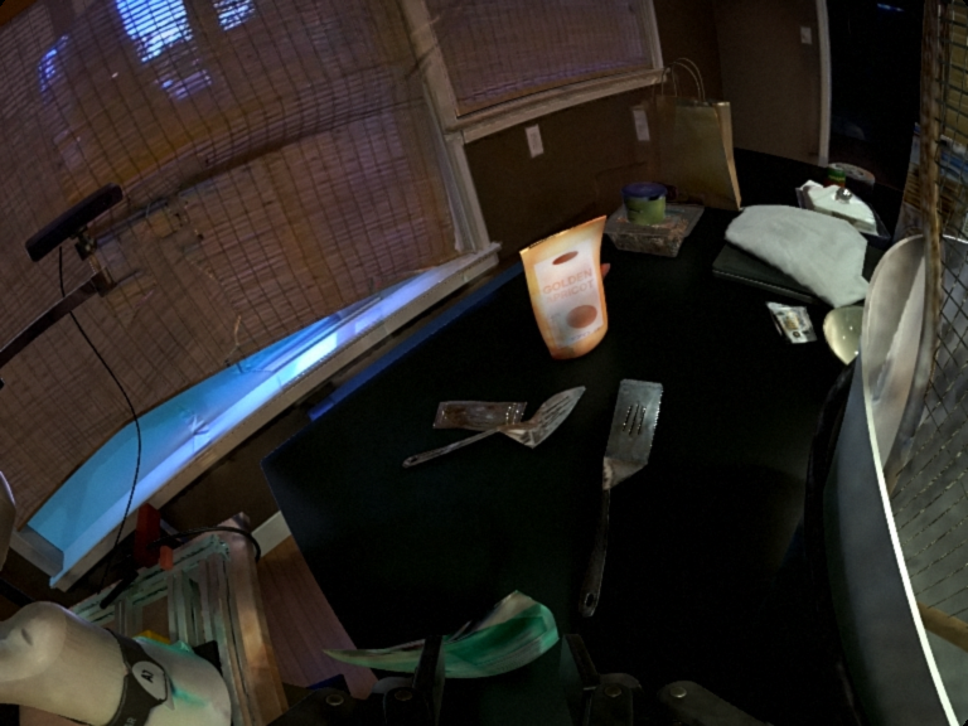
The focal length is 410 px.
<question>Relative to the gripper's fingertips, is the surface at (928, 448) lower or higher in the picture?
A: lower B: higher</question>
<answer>B</answer>
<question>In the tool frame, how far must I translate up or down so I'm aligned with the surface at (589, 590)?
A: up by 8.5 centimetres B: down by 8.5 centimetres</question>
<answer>B</answer>
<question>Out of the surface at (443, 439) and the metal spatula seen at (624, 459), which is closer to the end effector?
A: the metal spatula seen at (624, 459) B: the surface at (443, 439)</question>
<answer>A</answer>
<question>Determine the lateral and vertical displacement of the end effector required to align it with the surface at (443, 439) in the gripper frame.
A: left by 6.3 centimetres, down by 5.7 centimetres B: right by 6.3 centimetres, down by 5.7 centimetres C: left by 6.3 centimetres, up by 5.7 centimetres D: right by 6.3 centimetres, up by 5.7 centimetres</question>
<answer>C</answer>
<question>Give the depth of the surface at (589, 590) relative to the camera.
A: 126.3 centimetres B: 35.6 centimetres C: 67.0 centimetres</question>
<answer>B</answer>
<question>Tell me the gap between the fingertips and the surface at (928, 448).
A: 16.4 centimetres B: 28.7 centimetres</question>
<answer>B</answer>
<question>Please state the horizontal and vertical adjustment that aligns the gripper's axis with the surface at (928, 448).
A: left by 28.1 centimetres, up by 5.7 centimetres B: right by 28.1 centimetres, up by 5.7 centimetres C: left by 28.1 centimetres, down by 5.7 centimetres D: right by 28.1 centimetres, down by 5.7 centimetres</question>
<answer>B</answer>
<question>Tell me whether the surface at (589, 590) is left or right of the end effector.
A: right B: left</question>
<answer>A</answer>
